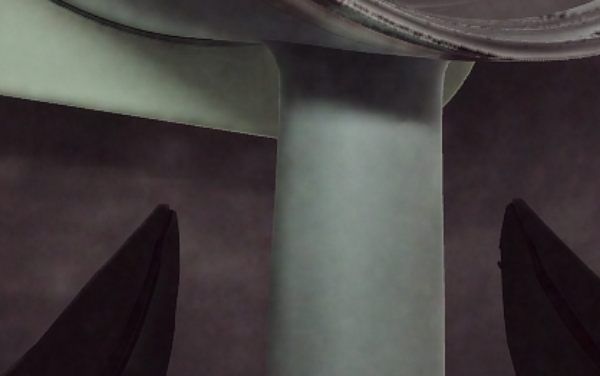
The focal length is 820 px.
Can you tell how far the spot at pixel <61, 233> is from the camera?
0.222 meters.

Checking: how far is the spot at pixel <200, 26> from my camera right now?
0.128 meters.

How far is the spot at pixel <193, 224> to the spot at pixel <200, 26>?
0.120 meters.

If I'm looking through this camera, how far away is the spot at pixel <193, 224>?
0.241 meters.

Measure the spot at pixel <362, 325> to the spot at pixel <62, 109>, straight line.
0.124 meters.

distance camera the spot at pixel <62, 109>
0.216 meters.

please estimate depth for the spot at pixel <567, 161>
0.320 meters.

